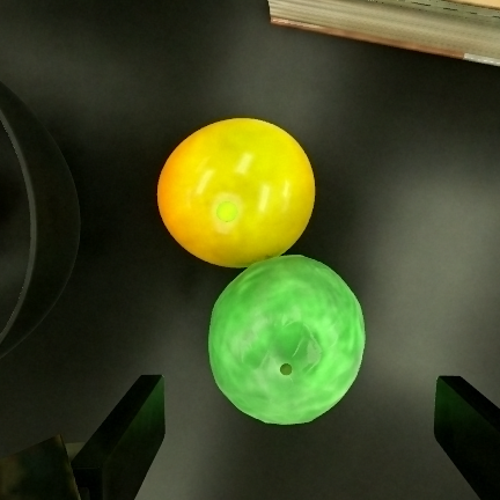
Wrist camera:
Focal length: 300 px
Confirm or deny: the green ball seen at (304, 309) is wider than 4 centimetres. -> yes
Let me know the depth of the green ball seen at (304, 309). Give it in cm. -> 12.0 centimetres
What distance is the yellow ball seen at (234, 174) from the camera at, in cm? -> 12.3 centimetres
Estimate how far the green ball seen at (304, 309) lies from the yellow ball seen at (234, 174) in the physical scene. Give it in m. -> 0.061 metres
